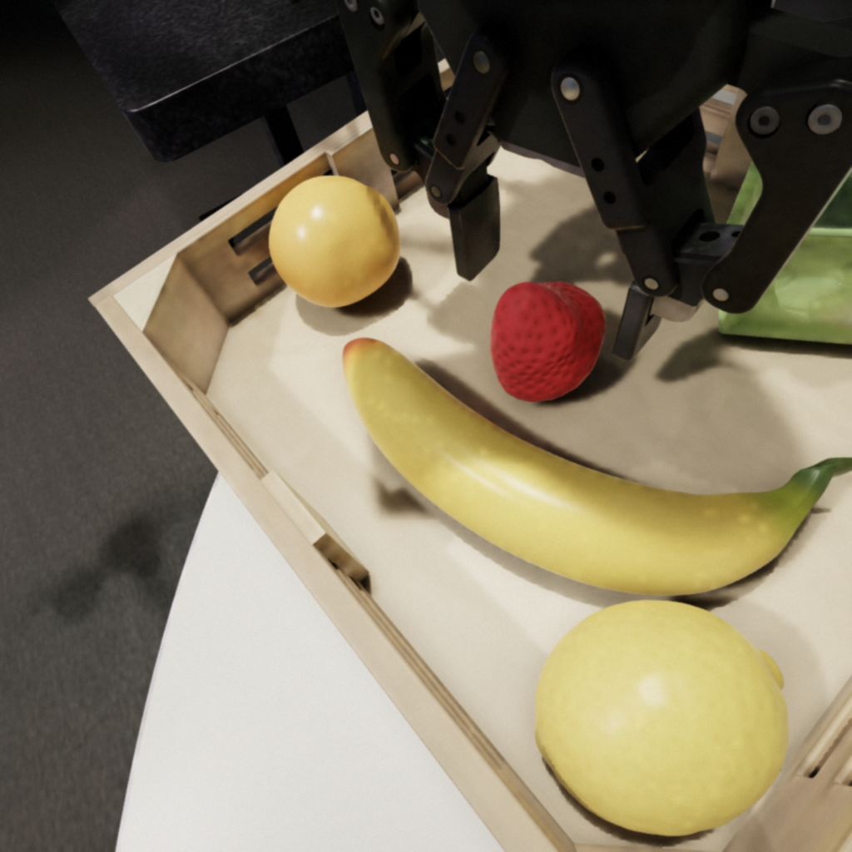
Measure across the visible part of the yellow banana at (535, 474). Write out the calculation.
Actual span: about 13.9 cm
Edges: (368, 433), (790, 538)
Span in pixels = sqrt((790 - 368)^2 + (538 - 433)^2) = 435 px
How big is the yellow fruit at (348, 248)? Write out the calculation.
Actual span: about 5.7 cm
Edges: (275, 212), (393, 271)
Span in pixels = sqrt((393 - 275)^2 + (271 - 212)^2) = 132 px
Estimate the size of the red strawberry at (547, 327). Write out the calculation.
Actual span: about 4.5 cm
Edges: (547, 282), (547, 400)
Span in pixels = 400 - 282 = 118 px
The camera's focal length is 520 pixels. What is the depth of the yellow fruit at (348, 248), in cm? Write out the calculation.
Distance = focal length * actual span / span in pixels = 520 * 5.7 / 132 = 22.5 cm
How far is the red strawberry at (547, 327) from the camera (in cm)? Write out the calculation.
Distance = focal length * actual span / span in pixels = 520 * 4.5 / 118 = 19.8 cm
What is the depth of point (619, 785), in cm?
11.5
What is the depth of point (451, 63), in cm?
14.1
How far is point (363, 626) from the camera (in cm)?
13.8
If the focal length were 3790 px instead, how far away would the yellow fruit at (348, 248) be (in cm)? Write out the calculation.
Distance = focal length * actual span / span in pixels = 3790 * 5.7 / 132 = 163.7 cm
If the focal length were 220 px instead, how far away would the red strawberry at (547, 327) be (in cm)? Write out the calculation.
Distance = focal length * actual span / span in pixels = 220 * 4.5 / 118 = 8.4 cm
